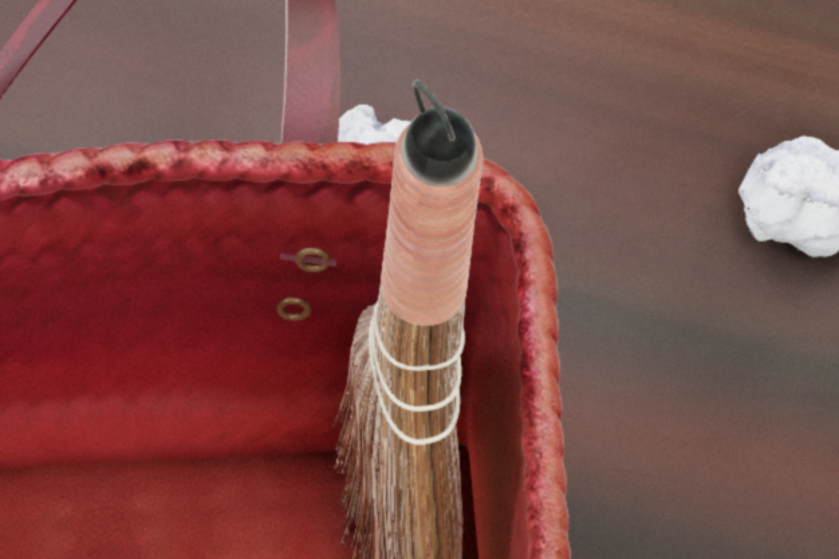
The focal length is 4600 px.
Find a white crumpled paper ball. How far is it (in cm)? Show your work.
Position in the image: (775, 195)
Opposite edges: (785, 242), (832, 148)
Size in the image = sqrt((832 - 785)^2 + (242 - 148)^2) = 105 px
Actual size: about 3.7 cm
Distance from the camera = focal length * actual size / size in the image = 4600 * 3.7 / 105 = 162.1 cm
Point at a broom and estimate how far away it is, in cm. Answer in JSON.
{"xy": [389, 453], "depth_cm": 145.4}
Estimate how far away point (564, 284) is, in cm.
165.3
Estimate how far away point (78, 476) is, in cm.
163.0
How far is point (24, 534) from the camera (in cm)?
162.1
